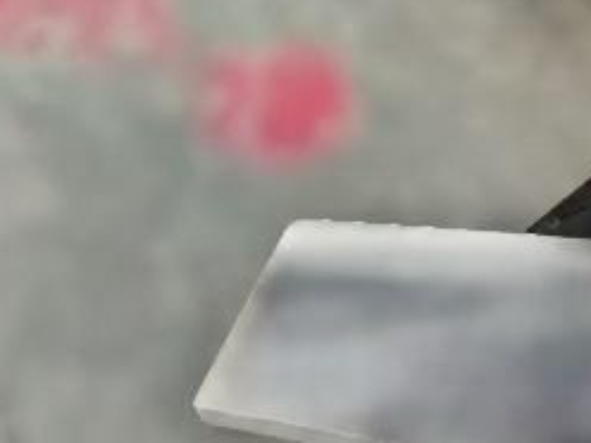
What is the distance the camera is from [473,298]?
0.24m

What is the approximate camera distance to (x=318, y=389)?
0.785 ft

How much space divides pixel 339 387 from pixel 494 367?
0.03 m

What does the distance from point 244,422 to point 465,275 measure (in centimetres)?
5.6

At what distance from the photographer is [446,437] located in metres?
0.23

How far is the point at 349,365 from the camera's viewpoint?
9.48 inches

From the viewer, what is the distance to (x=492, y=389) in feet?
0.78

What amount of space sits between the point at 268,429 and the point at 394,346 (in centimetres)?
3.1

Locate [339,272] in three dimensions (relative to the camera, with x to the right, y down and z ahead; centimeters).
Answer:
(0.9, 1.1, 24.8)

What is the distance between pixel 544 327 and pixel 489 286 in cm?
1.4

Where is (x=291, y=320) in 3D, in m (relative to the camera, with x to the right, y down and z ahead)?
(-0.001, 0.021, 0.245)

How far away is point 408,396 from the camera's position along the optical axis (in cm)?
23.7

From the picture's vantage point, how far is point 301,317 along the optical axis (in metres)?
0.24

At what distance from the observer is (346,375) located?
24.0 cm
